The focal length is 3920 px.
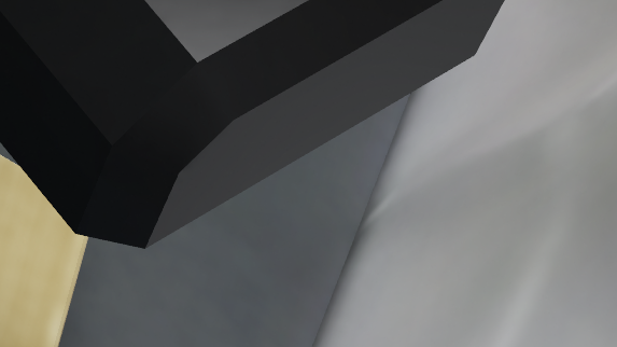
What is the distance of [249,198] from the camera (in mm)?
595

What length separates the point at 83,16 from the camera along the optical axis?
1.359 ft

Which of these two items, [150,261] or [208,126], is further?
[150,261]

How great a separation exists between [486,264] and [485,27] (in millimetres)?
116

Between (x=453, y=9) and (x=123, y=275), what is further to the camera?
(x=123, y=275)

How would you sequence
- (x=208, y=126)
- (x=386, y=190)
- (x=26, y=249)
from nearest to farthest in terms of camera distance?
(x=208, y=126) → (x=26, y=249) → (x=386, y=190)

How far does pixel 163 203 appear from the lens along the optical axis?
1.380ft

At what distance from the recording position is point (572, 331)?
53.5cm

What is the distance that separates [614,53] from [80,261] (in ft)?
0.35

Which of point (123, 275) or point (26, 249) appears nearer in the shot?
point (26, 249)

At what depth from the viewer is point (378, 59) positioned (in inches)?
16.98

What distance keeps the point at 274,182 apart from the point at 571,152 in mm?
55

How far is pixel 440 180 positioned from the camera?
59.1 cm

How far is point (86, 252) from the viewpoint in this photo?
1.846ft

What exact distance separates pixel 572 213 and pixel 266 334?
0.05 meters

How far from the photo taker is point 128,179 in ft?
1.37

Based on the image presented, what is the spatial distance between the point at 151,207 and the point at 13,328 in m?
0.10

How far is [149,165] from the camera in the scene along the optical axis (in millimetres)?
415

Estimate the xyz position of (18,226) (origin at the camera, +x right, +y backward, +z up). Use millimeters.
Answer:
(-39, -530, -7)

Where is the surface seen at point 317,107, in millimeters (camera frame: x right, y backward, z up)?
(1, -430, 7)

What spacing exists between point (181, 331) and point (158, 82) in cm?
15.5

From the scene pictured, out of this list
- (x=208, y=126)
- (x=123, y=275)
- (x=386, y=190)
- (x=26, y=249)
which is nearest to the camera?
(x=208, y=126)

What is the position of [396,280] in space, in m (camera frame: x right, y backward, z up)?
(0.013, -0.571, -0.016)
